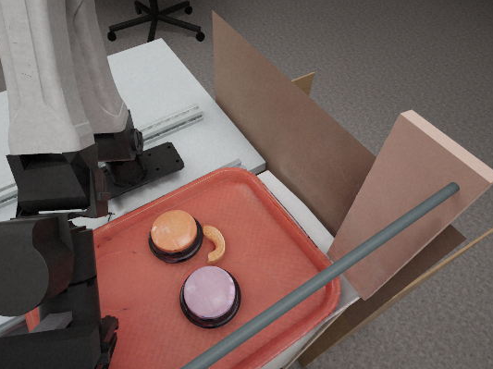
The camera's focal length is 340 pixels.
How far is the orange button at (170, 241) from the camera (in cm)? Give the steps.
Real span ≈ 8.3 cm
Opposite edges: (155, 256), (194, 218)
Apparent span = sqrt((194 - 155)^2 + (256 - 218)^2) = 54 px
Distance from the camera = focal length * real span / apparent span = 340 * 8.3 / 54 = 52.3 cm
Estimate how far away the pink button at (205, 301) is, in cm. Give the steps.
Real span ≈ 8.5 cm
Opposite edges: (188, 319), (232, 275)
Apparent span = sqrt((232 - 188)^2 + (319 - 275)^2) = 62 px
Distance from the camera = focal length * real span / apparent span = 340 * 8.5 / 62 = 46.6 cm
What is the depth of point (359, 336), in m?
1.141
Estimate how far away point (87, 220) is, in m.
0.609
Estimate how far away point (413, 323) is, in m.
1.160
